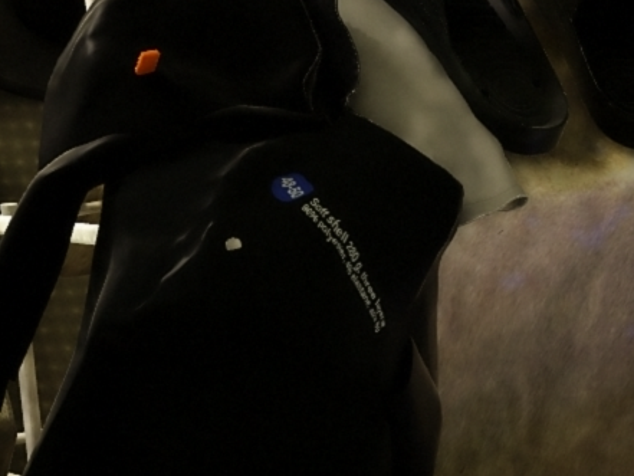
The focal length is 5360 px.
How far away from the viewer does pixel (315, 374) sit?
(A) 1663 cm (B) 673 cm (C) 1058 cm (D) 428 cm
D
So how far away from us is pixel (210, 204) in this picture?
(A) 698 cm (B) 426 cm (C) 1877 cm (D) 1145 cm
B
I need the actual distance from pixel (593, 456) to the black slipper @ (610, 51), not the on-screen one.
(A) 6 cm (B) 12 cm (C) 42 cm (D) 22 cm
C
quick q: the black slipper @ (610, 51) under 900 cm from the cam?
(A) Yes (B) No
A
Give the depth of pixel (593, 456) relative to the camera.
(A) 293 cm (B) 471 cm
B
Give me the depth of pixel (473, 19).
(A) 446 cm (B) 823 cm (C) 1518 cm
A
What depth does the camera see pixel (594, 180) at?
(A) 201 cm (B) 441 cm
B
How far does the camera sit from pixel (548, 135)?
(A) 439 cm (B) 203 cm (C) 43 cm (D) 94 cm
A
